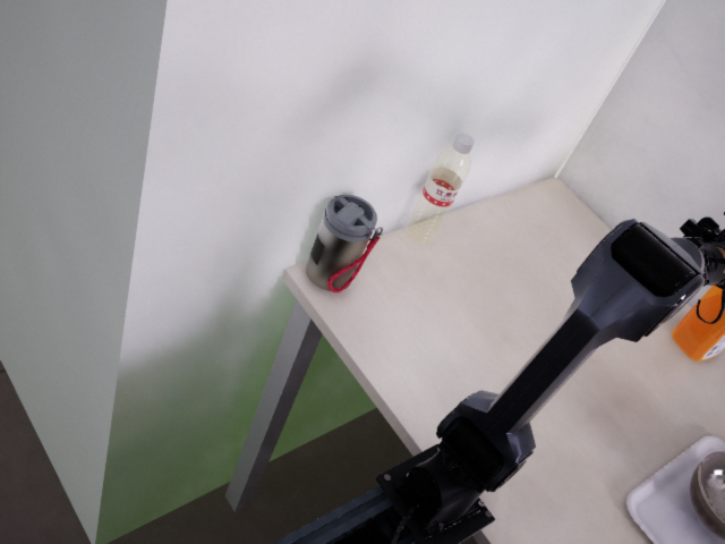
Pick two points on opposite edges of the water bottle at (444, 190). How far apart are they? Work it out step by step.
Real size ≈ 5.6 cm
Opposite edges: (426, 181), (456, 196)
Size in the image = √((456 - 426)² + (196 - 181)²) = 34 px
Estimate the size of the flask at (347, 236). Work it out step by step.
Real size ≈ 15.0 cm
Opposite edges: (329, 291), (361, 198)
Size in the image = √((361 - 329)² + (291 - 198)²) = 98 px
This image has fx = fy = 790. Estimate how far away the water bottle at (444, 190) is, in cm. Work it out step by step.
Depth = focal length · real size / size in the image = 790 · 5.6 / 34 = 130.1 cm
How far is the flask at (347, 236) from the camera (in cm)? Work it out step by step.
Depth = focal length · real size / size in the image = 790 · 15.0 / 98 = 120.9 cm
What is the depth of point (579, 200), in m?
1.625
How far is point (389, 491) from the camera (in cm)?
100.6
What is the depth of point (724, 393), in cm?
135.9
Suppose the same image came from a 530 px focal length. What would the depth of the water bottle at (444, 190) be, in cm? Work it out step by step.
Depth = focal length · real size / size in the image = 530 · 5.6 / 34 = 87.3 cm
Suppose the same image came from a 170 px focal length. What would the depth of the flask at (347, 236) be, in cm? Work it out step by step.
Depth = focal length · real size / size in the image = 170 · 15.0 / 98 = 26.0 cm
